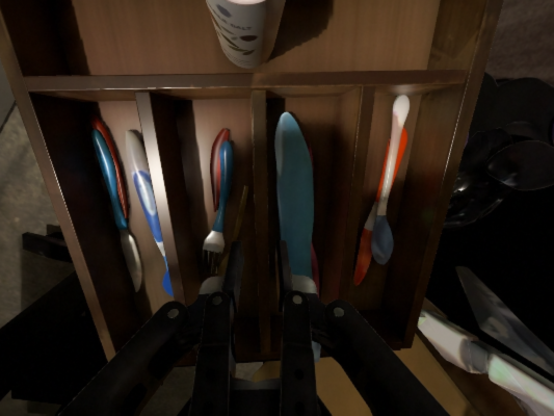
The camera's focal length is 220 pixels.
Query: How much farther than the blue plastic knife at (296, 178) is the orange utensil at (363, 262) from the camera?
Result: approximately 3.4 cm
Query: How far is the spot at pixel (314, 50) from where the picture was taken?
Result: approximately 16.5 cm
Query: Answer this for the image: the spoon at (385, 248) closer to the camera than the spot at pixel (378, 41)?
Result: no
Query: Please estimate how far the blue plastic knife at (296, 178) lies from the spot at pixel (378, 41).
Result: approximately 11.9 cm
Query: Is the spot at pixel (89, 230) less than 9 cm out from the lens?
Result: no
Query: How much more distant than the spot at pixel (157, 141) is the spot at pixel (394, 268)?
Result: approximately 9.2 cm
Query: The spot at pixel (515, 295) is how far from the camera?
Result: approximately 47.4 cm
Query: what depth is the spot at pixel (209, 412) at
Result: approximately 6.6 cm
